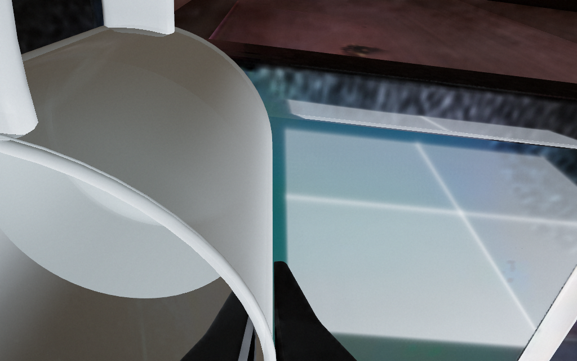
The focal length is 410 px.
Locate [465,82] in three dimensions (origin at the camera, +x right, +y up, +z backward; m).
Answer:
(0.102, 0.057, -0.234)

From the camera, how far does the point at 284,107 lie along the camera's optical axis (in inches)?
9.08

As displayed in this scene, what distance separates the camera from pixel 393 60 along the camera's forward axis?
0.30 metres

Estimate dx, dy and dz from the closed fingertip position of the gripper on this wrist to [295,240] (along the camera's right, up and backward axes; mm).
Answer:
(12, -13, -167)

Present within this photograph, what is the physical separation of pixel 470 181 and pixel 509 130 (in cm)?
3.9

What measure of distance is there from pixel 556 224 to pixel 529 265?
3.8 centimetres

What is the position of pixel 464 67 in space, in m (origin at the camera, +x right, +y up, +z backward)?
(0.131, 0.084, -0.304)

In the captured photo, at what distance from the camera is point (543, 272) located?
0.985ft

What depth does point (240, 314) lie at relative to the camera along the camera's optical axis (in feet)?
0.28

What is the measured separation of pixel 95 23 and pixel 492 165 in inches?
9.49

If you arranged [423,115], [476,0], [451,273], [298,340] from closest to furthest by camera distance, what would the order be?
[298,340]
[423,115]
[451,273]
[476,0]

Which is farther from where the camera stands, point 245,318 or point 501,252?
point 501,252

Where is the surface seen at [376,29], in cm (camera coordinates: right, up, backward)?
(8.8, 15.0, -40.4)

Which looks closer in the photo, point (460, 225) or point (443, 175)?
point (443, 175)

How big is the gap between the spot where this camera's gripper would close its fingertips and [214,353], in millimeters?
44

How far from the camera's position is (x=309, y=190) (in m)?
0.26

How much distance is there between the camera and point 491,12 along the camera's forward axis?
0.69 metres

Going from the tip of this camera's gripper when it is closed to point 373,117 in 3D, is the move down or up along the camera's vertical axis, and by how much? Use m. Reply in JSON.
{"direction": "up", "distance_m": 0.065}

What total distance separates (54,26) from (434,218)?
0.25m

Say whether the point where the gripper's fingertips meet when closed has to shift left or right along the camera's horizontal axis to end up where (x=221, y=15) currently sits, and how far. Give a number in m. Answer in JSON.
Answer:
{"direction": "left", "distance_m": 0.063}

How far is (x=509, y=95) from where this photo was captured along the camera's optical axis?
0.750 ft

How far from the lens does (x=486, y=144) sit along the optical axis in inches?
9.68

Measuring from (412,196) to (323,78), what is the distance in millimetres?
100

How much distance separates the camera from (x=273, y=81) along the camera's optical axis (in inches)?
8.77

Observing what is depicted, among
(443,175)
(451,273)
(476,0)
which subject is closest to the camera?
(443,175)

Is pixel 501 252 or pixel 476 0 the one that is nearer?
pixel 501 252

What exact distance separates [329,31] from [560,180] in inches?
8.56
